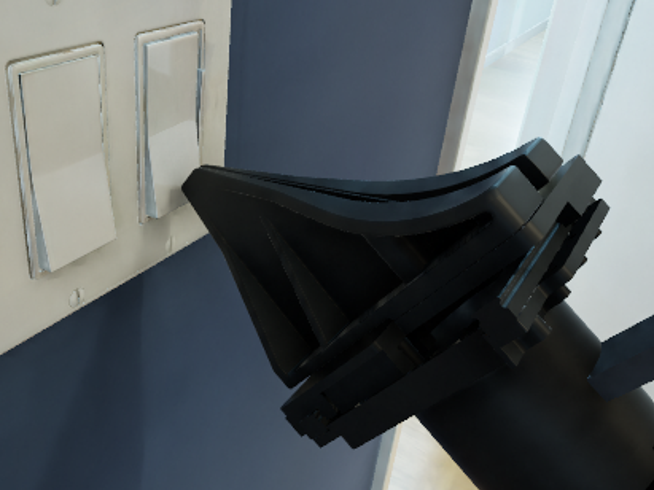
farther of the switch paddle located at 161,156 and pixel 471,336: switch paddle located at 161,156
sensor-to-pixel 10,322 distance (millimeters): 211
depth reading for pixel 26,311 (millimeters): 215
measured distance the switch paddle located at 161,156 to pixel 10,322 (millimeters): 72
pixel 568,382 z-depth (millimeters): 190
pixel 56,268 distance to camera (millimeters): 212
